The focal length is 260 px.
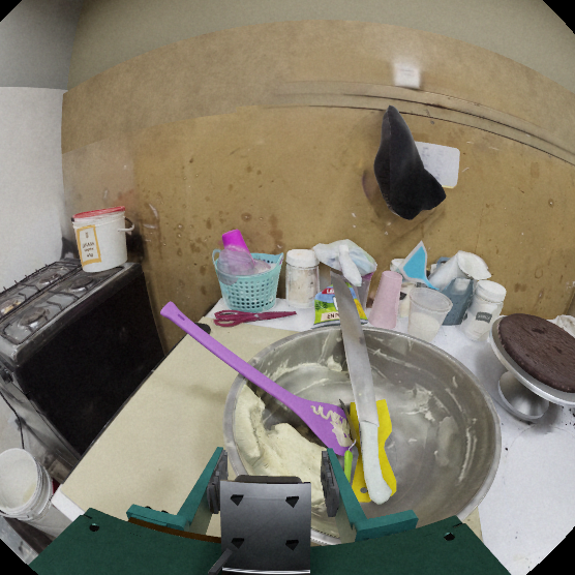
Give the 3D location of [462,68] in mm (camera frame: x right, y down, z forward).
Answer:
(493, -600, 432)

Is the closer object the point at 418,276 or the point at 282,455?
the point at 282,455

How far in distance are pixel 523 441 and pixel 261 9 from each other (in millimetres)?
1254

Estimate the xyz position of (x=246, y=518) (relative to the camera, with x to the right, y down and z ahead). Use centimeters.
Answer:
(-1.2, 6.9, 5.7)

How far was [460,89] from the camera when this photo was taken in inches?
18.27

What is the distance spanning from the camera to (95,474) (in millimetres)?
248

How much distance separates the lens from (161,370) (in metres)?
0.481

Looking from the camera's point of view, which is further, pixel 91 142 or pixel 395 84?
pixel 91 142

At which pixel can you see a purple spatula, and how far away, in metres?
[332,418], 0.358 metres

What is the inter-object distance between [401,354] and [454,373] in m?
0.101

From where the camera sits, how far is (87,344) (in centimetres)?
58.2

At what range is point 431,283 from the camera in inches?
25.35

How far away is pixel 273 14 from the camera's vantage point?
480mm

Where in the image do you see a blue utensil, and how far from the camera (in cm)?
(409, 266), 61.7 cm

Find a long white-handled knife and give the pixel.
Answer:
(371, 466)

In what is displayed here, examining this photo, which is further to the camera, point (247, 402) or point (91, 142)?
point (91, 142)

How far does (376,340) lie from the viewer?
0.428 meters

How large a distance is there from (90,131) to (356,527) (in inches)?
48.96

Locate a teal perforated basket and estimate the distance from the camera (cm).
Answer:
(259,300), 69.5 cm

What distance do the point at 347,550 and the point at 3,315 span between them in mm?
917

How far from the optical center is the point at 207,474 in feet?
0.380
